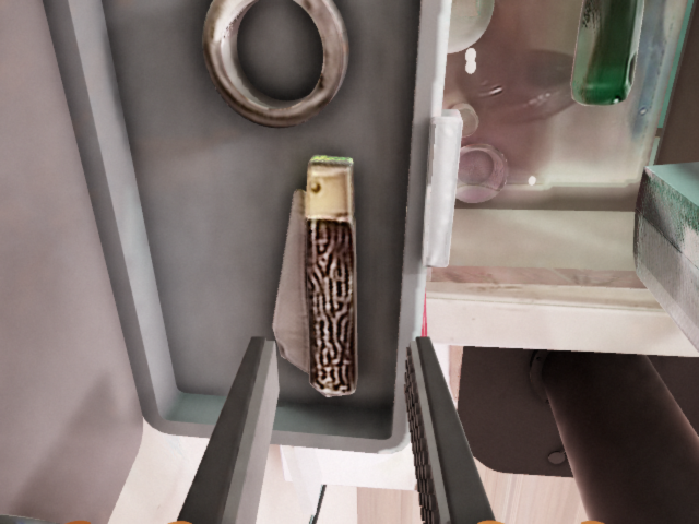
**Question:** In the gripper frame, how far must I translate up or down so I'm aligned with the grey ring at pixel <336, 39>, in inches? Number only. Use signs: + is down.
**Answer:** -3.6

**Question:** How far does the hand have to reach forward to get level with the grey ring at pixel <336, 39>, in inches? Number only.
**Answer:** 1.3

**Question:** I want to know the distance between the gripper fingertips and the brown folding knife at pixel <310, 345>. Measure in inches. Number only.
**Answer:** 1.8

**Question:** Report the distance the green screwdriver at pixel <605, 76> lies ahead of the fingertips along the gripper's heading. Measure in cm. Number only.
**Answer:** 8.8

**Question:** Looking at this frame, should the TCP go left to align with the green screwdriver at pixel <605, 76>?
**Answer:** no

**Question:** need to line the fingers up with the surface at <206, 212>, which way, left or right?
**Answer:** left

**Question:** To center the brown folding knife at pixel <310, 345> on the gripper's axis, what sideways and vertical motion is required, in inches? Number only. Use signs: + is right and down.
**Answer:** [-0.5, 0.8]

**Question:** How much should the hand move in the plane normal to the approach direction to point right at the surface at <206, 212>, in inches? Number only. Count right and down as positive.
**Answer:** [-2.0, -1.2]

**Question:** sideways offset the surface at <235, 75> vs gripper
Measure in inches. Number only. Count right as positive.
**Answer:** -1.3

